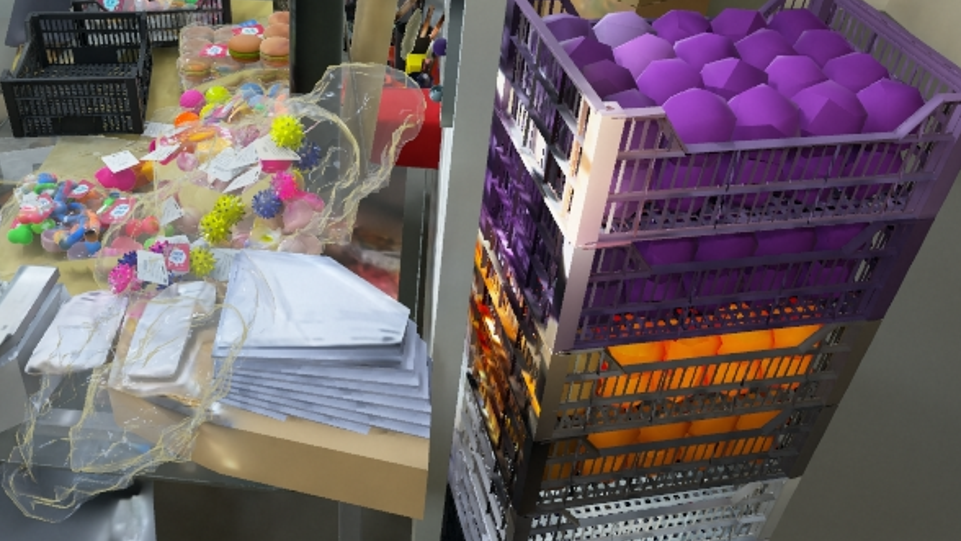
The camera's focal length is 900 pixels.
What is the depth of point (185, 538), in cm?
213.6
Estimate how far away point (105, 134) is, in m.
2.021
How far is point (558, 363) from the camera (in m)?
0.953
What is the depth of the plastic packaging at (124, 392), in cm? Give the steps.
Physical size ~ 40.4 cm
Opposite edges: (45, 521), (214, 246)
Size in the image = sqrt((214 - 45)**2 + (521 - 246)**2) = 323 px
Depth = focal length * physical size / size in the image = 900 * 40.4 / 323 = 112.6 cm
